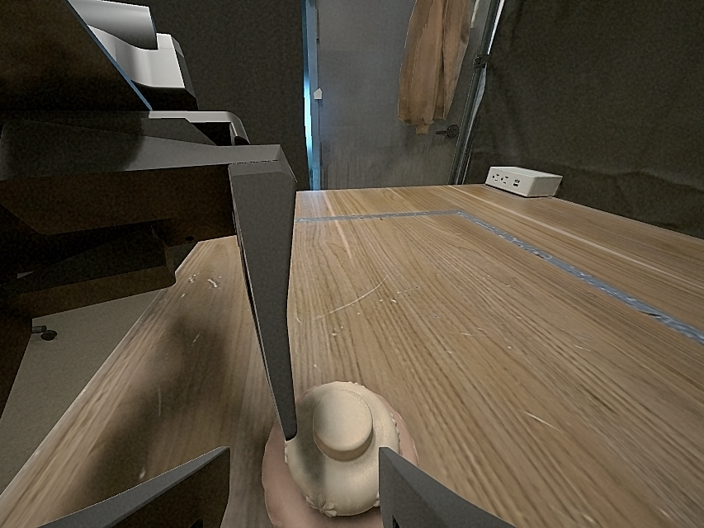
the white power socket box near (x=506, y=182) depth (from camera) (inches): 25.4
camera range to point (x=209, y=304) (inches): 8.9
point (x=144, y=270) / the white power socket box near (x=506, y=182) distance (inches): 29.2
less depth (point (x=196, y=441) vs point (x=144, y=270)): point (x=144, y=270)
distance from camera to point (x=9, y=355) (inches): 2.8
point (x=285, y=236) camera distance (inches): 2.8
point (x=398, y=421) camera range (inches): 5.2
point (x=219, y=40) distance from viewpoint (inches): 47.8
